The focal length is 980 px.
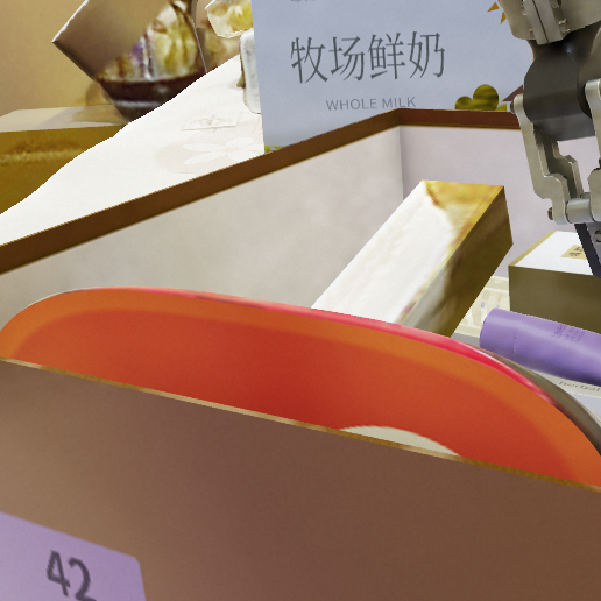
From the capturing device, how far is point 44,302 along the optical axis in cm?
30.3

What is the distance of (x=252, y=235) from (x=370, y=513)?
10.57 inches

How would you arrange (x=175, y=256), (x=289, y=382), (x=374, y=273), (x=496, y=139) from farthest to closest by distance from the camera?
(x=496, y=139) > (x=374, y=273) > (x=175, y=256) > (x=289, y=382)

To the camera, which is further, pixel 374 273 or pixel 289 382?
pixel 374 273

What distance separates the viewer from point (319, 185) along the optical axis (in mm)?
488

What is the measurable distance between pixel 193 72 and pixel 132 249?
1670 mm

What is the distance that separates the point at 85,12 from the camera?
198.4 centimetres

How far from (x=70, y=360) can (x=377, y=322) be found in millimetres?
101

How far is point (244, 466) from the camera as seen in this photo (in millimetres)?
208

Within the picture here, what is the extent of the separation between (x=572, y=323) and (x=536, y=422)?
245 millimetres

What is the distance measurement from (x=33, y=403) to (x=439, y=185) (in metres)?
0.299

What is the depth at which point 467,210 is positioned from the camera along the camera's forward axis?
18.44 inches

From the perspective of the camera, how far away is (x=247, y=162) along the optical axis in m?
0.440

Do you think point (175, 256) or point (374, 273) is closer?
point (175, 256)

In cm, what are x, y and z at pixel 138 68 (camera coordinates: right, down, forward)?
(-33.2, -47.6, 200.8)

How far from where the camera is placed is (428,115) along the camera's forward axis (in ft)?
1.744

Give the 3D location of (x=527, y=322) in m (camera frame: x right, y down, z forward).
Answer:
(0.095, 0.009, 0.408)

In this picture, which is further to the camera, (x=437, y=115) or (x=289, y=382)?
(x=437, y=115)

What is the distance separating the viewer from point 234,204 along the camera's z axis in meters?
0.436

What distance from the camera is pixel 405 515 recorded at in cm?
18.7

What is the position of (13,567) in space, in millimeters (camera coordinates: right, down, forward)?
(-75, 70, 271)

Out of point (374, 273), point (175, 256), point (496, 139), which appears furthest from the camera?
point (496, 139)
